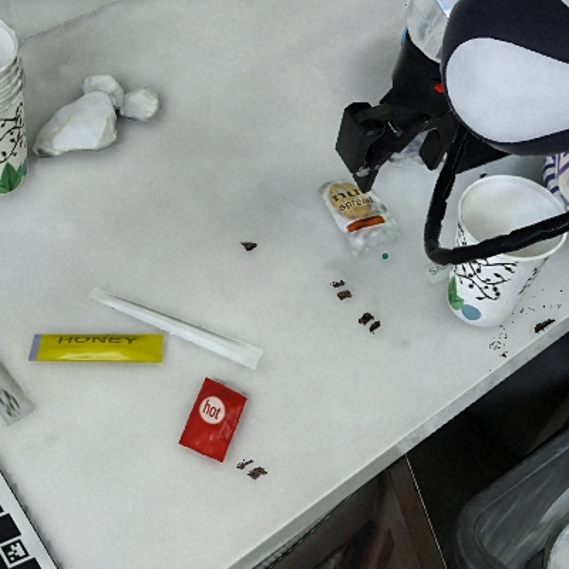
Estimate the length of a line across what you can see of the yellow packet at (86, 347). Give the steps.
Real span ≈ 10.7 cm
Edges: (31, 347), (161, 347)
Span in pixels = 161 − 31 = 130 px
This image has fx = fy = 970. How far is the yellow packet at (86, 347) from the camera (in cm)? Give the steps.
Depth = focal length × real span ÷ span in pixels = 970 × 10.7 ÷ 130 = 79.8 cm
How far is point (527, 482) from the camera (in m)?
1.105
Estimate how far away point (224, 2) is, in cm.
108.2
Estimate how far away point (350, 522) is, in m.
0.829
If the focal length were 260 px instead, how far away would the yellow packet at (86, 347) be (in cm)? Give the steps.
Depth = focal length × real span ÷ span in pixels = 260 × 10.7 ÷ 130 = 21.4 cm
